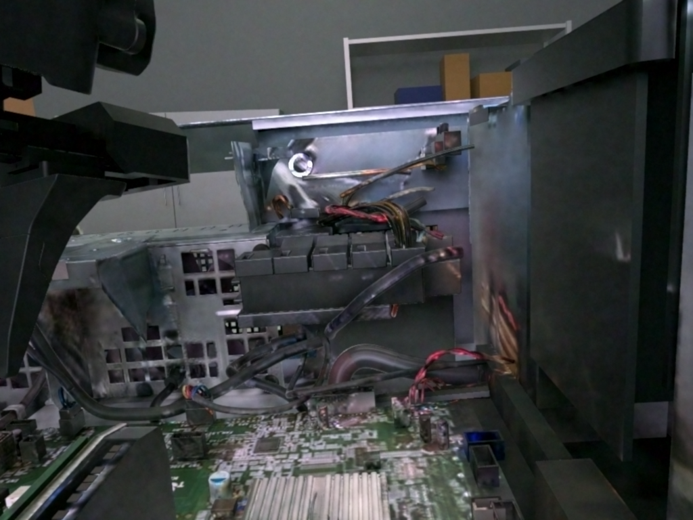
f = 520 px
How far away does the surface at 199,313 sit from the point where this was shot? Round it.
12 inches
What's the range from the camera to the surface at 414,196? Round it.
14 inches
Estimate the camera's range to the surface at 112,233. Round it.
14 inches
